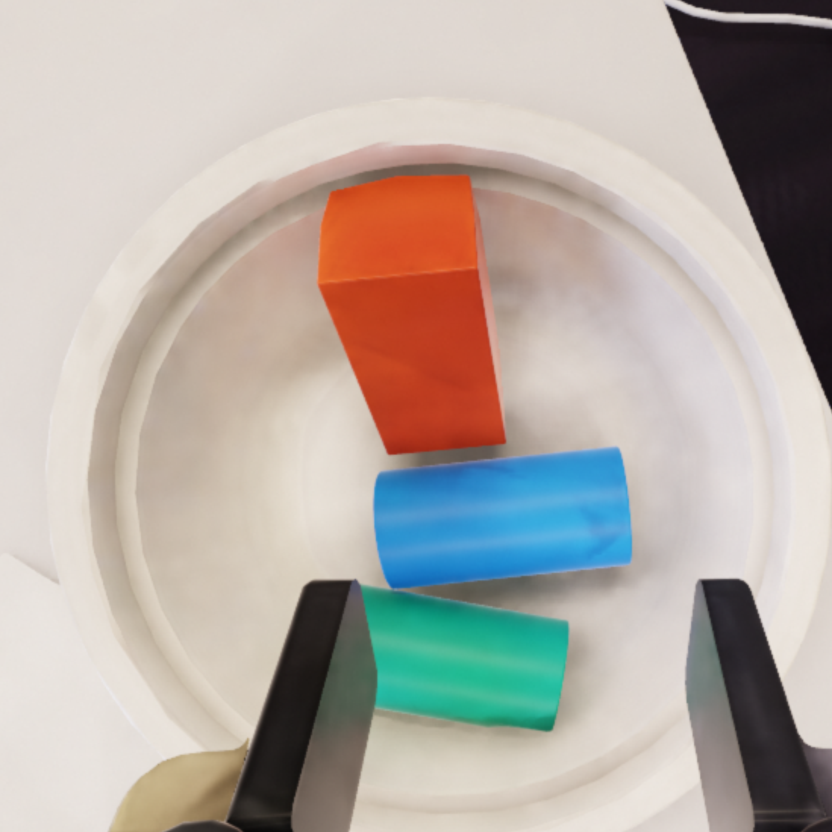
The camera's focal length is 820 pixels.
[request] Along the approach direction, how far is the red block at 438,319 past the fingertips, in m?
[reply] approximately 0.066 m
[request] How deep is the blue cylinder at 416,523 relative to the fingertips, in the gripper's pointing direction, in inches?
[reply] approximately 2.6 in
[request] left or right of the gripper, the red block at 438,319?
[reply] left
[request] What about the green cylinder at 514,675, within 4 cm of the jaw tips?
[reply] no
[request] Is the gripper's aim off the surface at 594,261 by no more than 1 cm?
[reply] no
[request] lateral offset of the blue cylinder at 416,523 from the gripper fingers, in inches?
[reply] left: 1.1 in
